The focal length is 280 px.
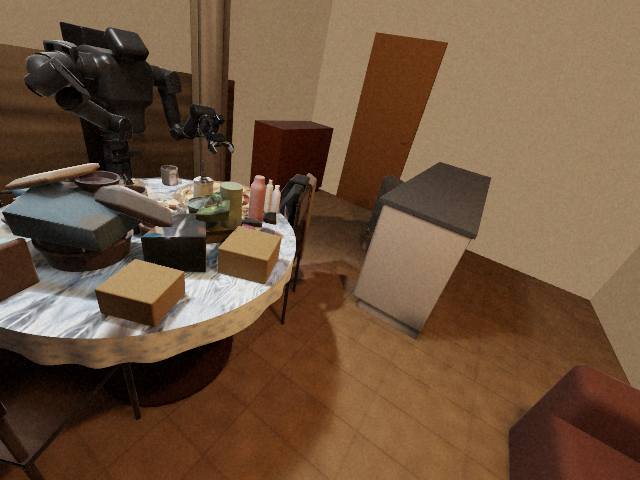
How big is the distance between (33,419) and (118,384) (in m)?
0.558

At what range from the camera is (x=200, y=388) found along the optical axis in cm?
137.7

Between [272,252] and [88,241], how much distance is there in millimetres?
520

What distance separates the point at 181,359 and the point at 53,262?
0.824 m

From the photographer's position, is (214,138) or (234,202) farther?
(214,138)

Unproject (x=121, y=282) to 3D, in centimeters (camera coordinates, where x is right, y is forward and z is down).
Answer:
(-54.0, 75.5, 11.6)

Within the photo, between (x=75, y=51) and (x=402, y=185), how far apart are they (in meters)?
1.897

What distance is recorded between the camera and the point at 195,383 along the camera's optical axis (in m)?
1.379

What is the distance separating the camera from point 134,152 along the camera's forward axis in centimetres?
136.9

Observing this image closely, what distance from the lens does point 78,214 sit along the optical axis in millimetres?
765

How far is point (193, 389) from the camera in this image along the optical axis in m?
1.357

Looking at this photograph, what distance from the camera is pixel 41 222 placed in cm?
72.0

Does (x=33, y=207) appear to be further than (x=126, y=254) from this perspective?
No

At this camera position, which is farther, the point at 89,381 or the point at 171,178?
the point at 171,178

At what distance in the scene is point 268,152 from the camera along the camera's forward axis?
10.162 feet

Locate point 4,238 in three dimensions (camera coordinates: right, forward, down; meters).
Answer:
(-0.983, 0.864, -0.005)

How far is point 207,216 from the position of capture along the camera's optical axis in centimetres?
98.1
